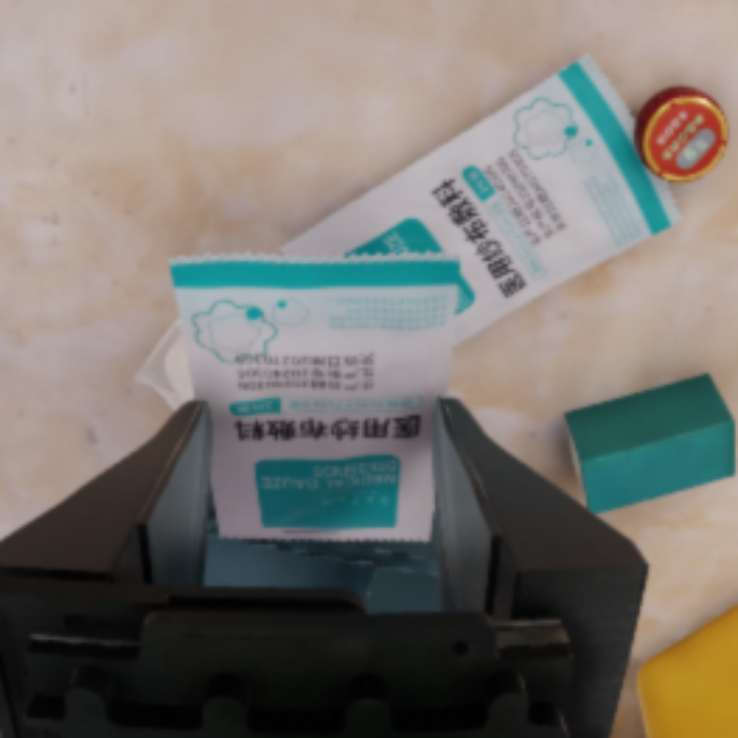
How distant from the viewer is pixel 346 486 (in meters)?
0.22

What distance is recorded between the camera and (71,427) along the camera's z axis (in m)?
0.29

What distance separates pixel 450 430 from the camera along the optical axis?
0.604 ft

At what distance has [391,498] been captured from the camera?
22.9cm

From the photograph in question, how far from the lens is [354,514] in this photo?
23.2 centimetres

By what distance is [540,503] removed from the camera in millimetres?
153

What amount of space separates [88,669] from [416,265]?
0.10m

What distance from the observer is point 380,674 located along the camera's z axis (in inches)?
4.78

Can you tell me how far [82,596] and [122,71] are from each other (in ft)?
0.48

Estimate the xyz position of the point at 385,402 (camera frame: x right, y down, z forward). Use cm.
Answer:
(0.4, 0.8, 20.1)

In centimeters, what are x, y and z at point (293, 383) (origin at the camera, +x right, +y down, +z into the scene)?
(-1.7, 0.3, 19.6)

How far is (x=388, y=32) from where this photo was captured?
8.40 inches

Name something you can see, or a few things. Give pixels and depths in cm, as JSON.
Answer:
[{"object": "teal small block", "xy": [680, 422], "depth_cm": 26.7}, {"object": "small red disc", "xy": [697, 127], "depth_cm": 22.1}]

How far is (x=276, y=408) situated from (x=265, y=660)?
0.09 meters
